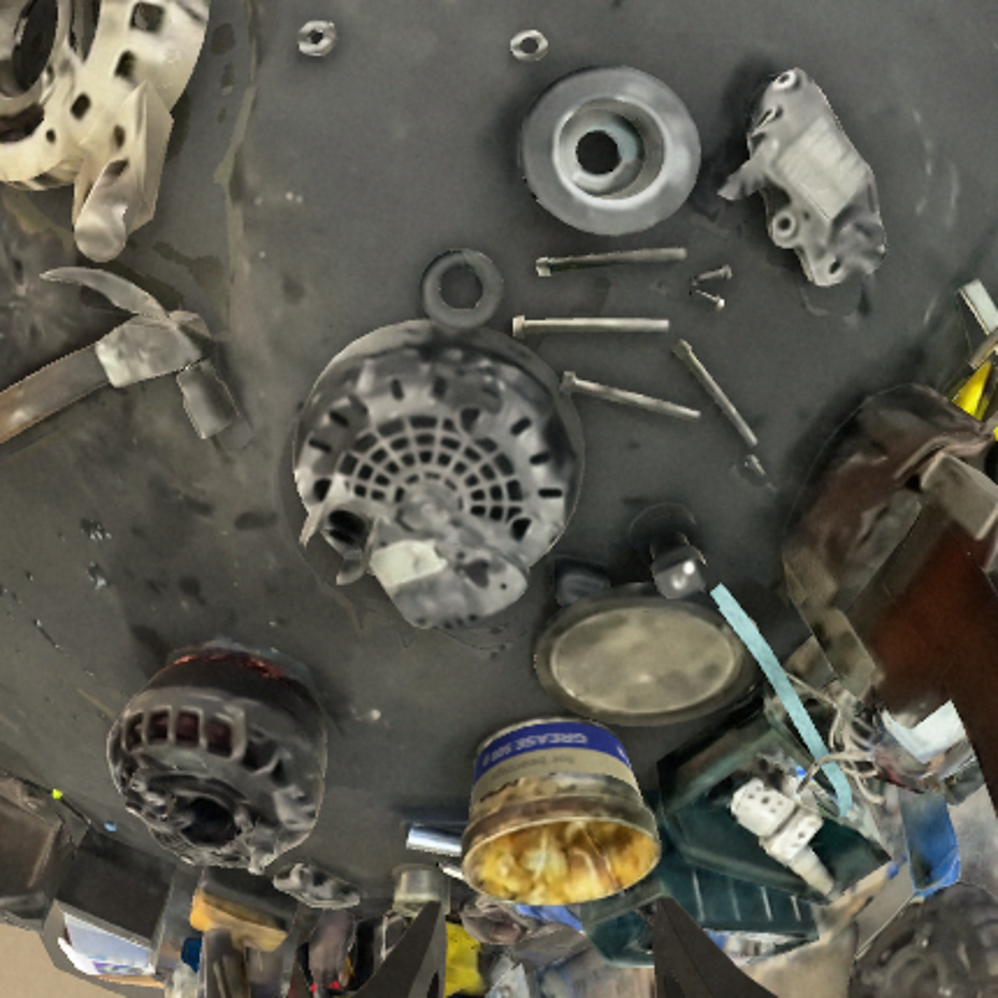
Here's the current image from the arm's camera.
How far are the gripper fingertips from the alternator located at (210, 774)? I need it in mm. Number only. 237
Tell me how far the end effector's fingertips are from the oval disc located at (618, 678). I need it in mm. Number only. 217
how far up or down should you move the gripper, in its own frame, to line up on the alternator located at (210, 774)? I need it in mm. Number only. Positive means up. -81
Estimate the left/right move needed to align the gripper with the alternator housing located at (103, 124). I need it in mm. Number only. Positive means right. -140
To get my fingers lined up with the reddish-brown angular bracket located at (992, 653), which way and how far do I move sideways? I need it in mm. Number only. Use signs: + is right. 153
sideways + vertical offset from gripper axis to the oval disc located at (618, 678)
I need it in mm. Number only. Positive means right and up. [45, -51]
